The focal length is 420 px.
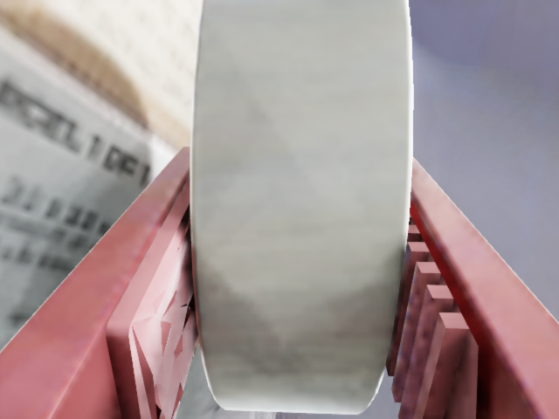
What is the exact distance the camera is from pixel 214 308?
5.3cm

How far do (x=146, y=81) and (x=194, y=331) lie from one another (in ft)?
0.343

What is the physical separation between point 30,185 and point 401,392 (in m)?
0.106

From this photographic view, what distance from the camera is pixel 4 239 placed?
11.0 centimetres

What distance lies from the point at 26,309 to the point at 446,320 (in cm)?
12.2

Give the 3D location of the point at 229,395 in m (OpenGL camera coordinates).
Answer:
(-0.008, -0.029, -0.065)

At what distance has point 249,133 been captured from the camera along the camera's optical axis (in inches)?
1.90

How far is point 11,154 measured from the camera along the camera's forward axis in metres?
0.106

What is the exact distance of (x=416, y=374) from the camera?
0.145 feet

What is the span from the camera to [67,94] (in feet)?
0.379

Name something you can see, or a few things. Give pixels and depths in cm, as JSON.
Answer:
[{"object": "tape roll", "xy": [281, 80], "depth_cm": 4.9}]

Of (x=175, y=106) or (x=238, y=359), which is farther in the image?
(x=175, y=106)

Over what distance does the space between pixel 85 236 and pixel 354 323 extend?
4.17 inches

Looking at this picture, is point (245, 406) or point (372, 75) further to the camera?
point (245, 406)

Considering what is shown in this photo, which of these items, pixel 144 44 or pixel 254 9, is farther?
pixel 144 44

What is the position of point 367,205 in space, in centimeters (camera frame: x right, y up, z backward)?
(1.0, 0.0, -4.8)

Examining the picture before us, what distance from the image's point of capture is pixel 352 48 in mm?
49

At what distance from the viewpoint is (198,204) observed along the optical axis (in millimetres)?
49
